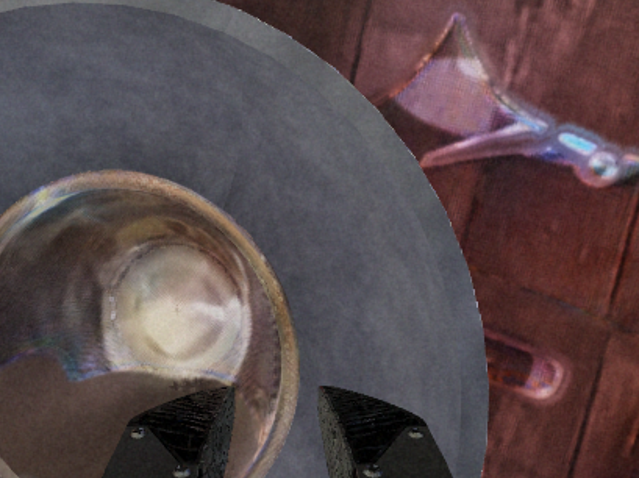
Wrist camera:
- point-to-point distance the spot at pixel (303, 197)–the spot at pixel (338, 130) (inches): 3.3
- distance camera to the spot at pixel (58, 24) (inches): 7.3
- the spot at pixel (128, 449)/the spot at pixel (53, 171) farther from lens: spot at pixel (53, 171)
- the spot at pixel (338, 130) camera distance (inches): 7.6
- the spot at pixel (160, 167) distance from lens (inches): 11.7
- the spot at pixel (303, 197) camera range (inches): 10.8
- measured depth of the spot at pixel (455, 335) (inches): 7.0
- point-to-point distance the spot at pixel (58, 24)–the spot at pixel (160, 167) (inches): 4.7
